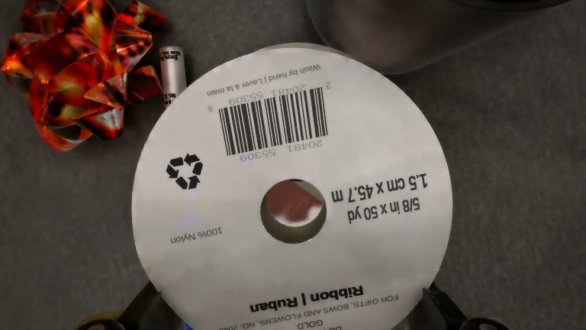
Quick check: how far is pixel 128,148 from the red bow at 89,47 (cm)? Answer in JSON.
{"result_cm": 5.4}
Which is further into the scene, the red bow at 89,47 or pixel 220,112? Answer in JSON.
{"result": "red bow at 89,47"}
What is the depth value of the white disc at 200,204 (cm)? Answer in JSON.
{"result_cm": 11.4}
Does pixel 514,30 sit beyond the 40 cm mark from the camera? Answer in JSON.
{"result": false}
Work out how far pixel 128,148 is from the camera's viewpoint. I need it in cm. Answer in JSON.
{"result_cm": 18.6}
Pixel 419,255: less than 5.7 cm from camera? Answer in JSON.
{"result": false}
